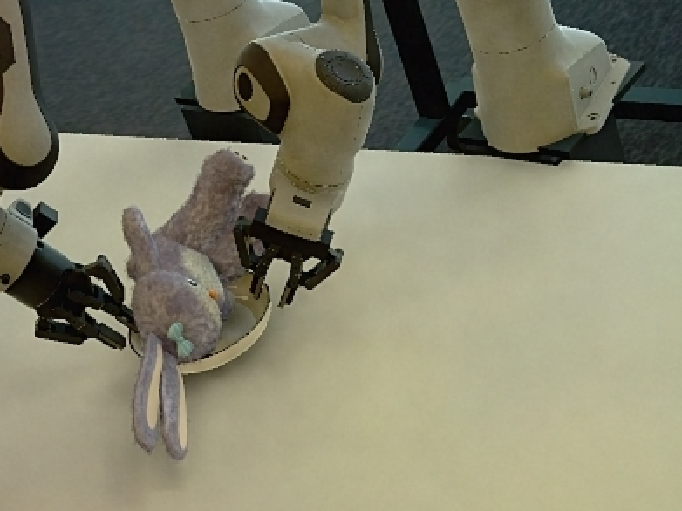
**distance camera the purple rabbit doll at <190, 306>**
237 centimetres

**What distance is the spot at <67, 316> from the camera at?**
245 centimetres

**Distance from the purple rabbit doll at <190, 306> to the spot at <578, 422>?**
48 centimetres

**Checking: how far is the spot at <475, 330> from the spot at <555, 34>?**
43 centimetres

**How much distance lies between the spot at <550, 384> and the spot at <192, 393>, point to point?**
44 centimetres

